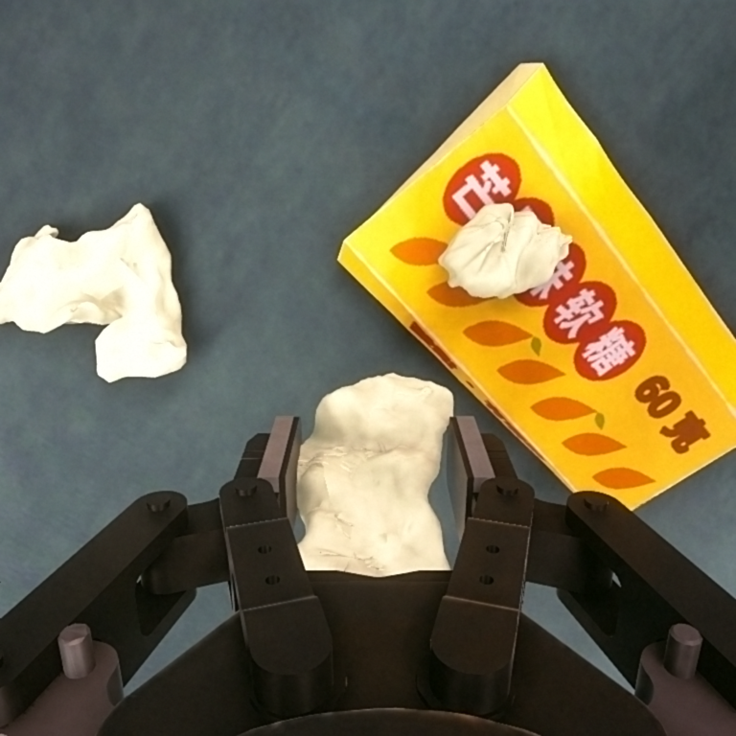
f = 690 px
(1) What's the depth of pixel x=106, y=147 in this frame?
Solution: 23.7 cm
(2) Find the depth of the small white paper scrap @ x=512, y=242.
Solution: 21.0 cm
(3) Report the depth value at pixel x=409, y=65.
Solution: 22.8 cm
